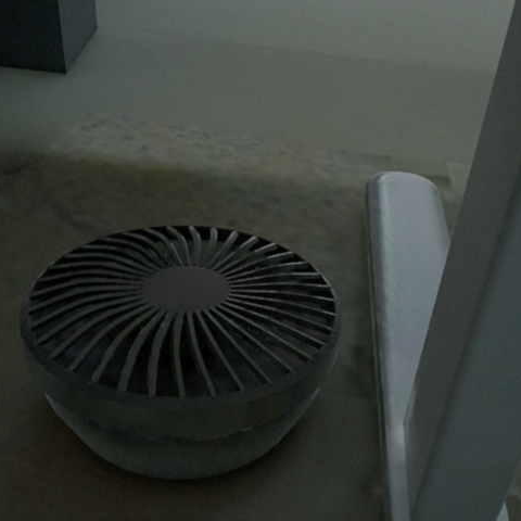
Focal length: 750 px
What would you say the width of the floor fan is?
187 mm
